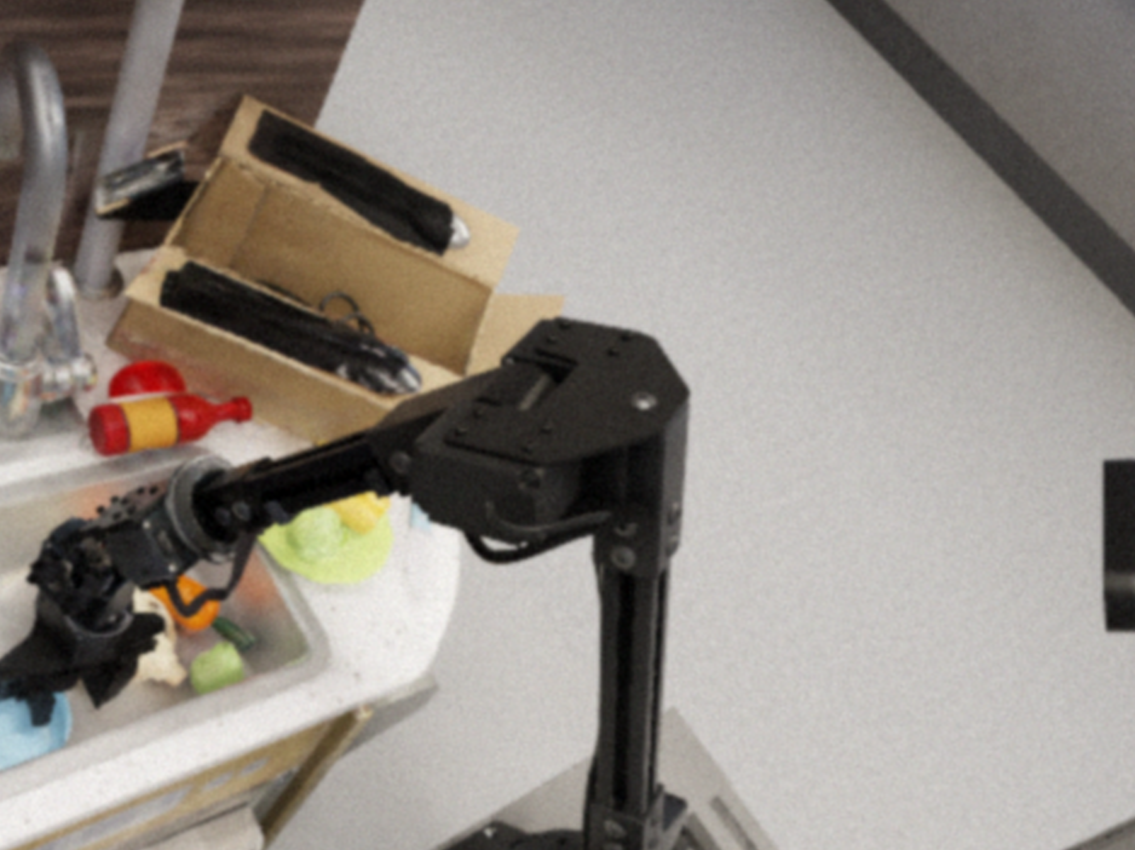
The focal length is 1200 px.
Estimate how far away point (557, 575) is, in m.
1.668
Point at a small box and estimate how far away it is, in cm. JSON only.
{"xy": [223, 233], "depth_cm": 86.8}
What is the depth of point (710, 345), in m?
2.140
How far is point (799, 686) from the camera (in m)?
1.730
